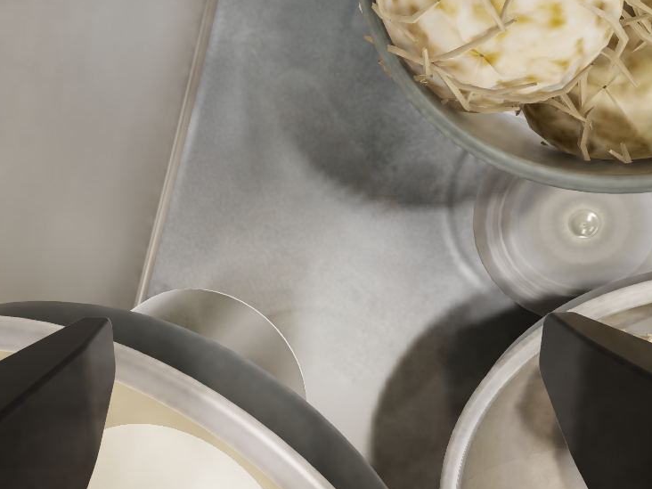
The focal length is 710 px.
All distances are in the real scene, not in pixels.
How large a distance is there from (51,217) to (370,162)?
170mm

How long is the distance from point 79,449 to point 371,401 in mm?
348

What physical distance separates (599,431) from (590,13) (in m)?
0.160

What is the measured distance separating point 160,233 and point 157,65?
0.366 ft

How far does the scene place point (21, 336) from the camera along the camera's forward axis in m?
0.169

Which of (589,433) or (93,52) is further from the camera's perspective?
(93,52)

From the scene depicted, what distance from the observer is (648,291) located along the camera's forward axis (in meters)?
0.291

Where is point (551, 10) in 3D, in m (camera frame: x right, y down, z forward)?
(0.066, -0.069, 0.212)

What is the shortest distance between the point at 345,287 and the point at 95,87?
0.180 metres

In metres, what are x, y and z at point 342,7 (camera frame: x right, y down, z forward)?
(0.009, -0.125, 0.371)

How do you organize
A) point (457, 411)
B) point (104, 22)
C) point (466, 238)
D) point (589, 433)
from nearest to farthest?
point (589, 433) → point (104, 22) → point (466, 238) → point (457, 411)

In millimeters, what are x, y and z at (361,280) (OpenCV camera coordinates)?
(20, 20, 412)

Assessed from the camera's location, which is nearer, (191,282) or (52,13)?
(52,13)

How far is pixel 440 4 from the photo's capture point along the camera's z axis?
218 millimetres

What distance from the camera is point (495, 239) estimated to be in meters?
0.386

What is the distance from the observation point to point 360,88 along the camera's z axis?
0.381 metres

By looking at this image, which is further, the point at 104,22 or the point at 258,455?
the point at 104,22

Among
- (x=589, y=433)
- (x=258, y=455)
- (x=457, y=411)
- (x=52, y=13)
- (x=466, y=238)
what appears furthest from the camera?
(x=457, y=411)

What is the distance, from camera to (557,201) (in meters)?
0.373

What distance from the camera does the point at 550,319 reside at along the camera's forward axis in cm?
11.1

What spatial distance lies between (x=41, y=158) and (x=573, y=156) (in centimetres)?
21.7

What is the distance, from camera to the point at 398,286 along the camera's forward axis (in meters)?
0.408

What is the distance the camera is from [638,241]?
0.369 metres
